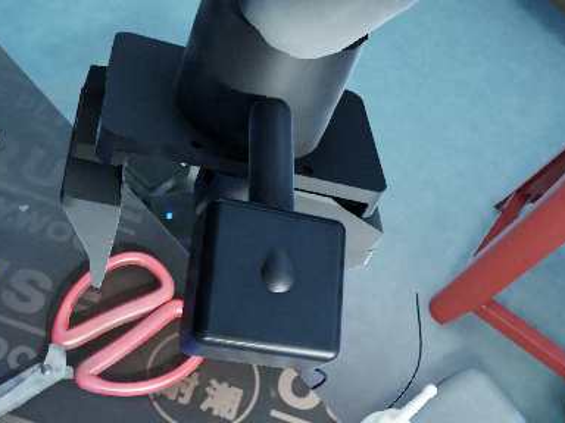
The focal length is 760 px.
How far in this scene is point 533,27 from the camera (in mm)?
2089

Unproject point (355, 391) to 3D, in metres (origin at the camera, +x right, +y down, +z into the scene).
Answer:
(0.129, 0.319, 1.347)

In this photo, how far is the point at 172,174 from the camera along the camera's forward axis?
2.915 ft

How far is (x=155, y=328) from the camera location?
1.441 ft

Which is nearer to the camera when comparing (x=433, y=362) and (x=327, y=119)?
(x=327, y=119)

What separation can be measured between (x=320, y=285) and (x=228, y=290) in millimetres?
26

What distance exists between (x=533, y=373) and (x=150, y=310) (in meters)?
1.181

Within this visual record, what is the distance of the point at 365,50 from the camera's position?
186.5cm

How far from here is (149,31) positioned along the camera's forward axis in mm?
1726

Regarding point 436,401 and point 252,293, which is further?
point 436,401

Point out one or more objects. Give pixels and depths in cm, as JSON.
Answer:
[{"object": "red scissors", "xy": [84, 372], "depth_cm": 41.4}]

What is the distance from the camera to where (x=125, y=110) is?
255 mm

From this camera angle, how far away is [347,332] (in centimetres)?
141.0

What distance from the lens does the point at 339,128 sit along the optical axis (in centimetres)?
29.3

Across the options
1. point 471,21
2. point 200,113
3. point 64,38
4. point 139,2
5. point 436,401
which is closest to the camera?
point 200,113

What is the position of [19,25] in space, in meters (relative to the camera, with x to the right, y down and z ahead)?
(-0.557, -0.395, 1.644)

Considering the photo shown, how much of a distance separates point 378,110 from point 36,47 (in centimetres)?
76.0

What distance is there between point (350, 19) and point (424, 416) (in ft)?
3.269
